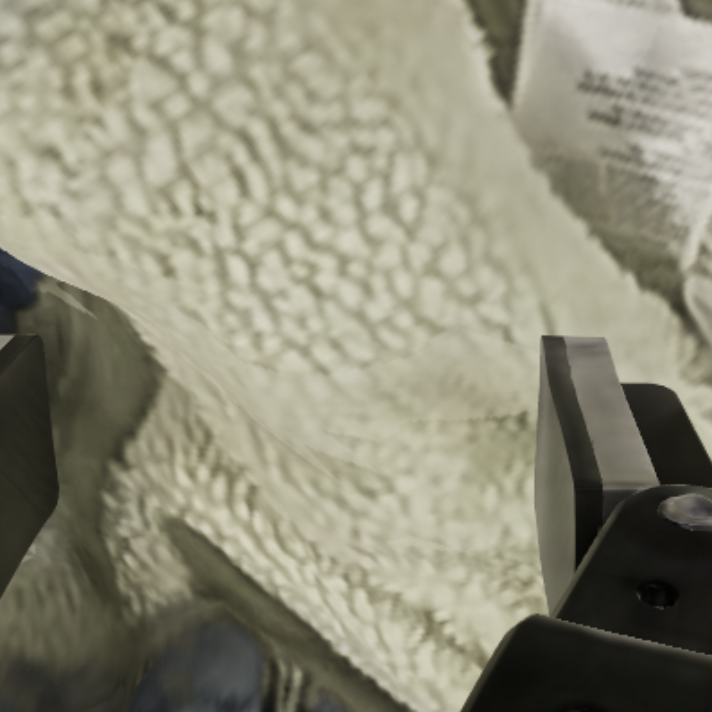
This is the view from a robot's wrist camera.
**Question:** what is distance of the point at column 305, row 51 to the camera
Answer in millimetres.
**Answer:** 155 millimetres.

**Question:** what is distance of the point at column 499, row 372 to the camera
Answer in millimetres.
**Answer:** 190 millimetres.

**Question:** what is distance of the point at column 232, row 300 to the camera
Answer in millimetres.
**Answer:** 169 millimetres.

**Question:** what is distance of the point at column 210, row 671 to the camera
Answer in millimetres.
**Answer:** 257 millimetres.

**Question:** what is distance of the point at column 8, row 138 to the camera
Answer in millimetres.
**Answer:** 152 millimetres.

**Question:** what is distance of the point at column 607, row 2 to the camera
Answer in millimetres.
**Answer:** 178 millimetres.

